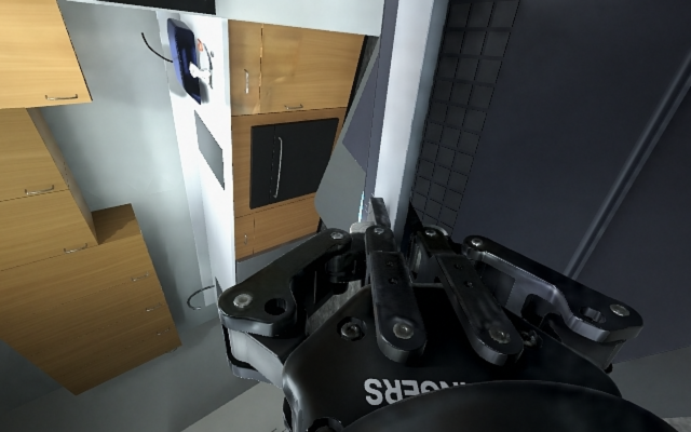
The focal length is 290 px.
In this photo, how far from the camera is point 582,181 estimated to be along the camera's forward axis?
8.15 inches

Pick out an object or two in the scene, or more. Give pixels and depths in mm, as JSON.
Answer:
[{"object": "kitchen drawer", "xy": [248, 61], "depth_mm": 1355}]

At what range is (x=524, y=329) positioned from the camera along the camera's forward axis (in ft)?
0.290

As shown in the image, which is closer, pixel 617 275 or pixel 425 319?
pixel 425 319

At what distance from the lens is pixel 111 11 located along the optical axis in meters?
1.440

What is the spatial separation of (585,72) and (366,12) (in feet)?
4.832

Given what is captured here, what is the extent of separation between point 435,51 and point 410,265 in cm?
8.6

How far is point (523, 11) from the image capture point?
0.208m

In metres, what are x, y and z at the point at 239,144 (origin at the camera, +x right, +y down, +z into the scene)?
(-0.583, -0.394, 1.613)

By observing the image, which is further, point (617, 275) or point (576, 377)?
point (617, 275)

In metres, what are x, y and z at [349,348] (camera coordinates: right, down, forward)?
(0.001, 0.034, 0.076)

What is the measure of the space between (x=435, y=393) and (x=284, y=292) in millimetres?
56

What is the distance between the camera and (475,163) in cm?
26.5

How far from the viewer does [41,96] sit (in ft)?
4.103

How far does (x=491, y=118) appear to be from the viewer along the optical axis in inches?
9.60

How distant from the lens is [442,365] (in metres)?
0.074

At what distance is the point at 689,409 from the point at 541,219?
0.277 m

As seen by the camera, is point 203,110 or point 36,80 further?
point 203,110
